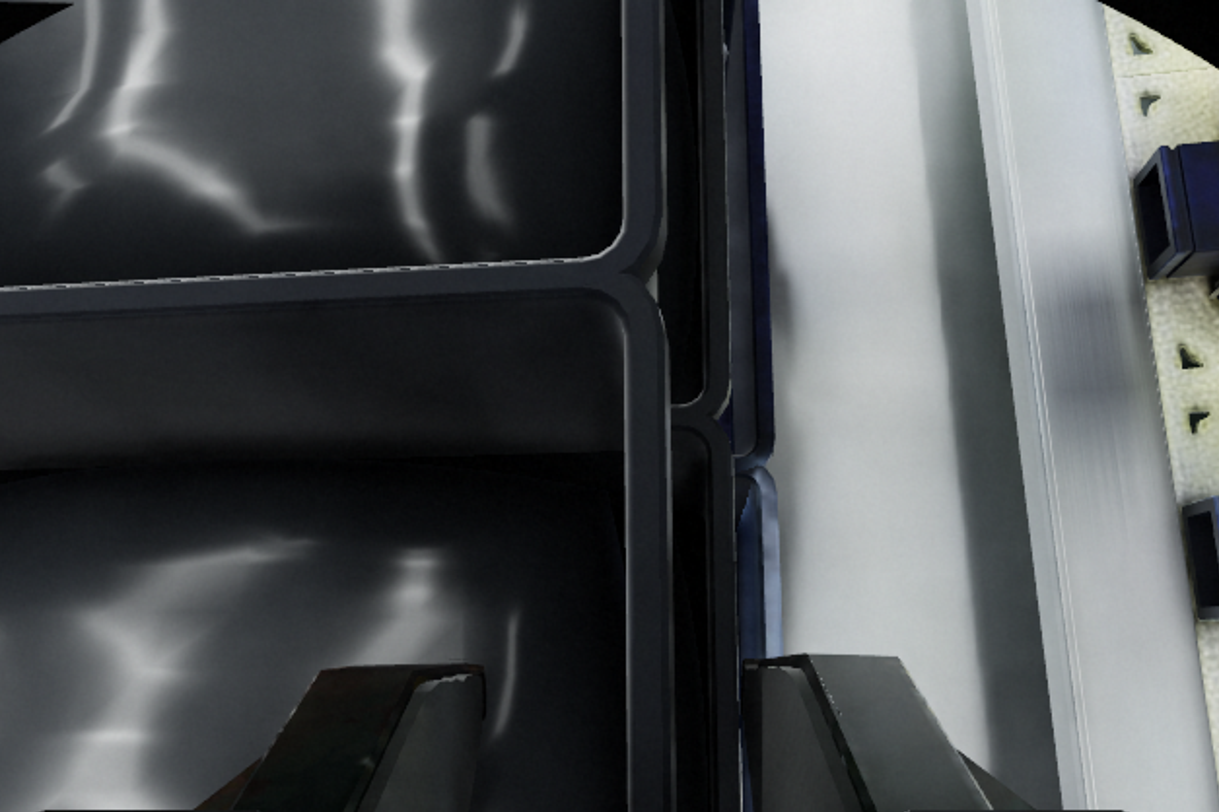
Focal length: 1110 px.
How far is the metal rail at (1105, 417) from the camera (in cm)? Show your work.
True size ≈ 2.7 cm
Edge pixels: (1018, 431), (1162, 409)
Size in the image = √((1162 - 1018)² + (431 - 409)²) = 146 px
Distance from the camera = focal length · true size / size in the image = 1110 · 2.7 / 146 = 20.5 cm
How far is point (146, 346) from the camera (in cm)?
10.8
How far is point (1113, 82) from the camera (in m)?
0.22
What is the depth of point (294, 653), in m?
0.12
